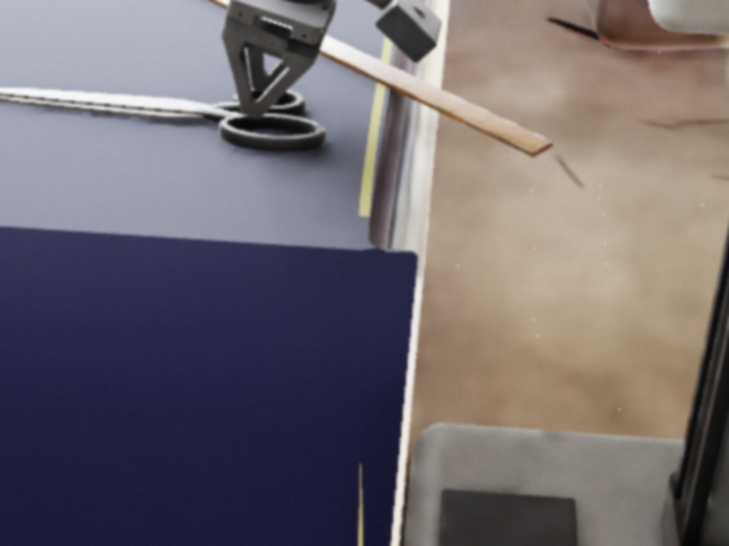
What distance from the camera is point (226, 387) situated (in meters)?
0.76

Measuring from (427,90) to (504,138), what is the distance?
0.09 metres

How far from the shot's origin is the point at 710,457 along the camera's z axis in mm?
1262

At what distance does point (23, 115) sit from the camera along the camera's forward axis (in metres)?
1.00

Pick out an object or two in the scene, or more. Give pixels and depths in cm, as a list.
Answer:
- scissors (224, 114): 98.8 cm
- long wooden ruler (531, 141): 97.5 cm

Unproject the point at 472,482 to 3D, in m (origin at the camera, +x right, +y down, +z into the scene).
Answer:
(0.122, 0.238, 1.526)

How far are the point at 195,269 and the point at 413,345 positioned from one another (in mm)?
145

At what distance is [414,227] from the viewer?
944 millimetres

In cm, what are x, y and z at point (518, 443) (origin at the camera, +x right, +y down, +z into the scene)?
(18.1, 20.0, 158.1)

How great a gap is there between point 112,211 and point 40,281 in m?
0.09

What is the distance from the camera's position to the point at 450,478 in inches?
60.31

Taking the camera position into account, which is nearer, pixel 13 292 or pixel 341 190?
pixel 13 292

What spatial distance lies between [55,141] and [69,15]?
21.4 cm

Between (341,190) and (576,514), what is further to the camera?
(576,514)

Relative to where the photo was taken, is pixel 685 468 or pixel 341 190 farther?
pixel 685 468

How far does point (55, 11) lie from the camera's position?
1149 mm

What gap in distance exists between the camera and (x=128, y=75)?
3.467 feet

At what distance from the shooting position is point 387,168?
967 mm
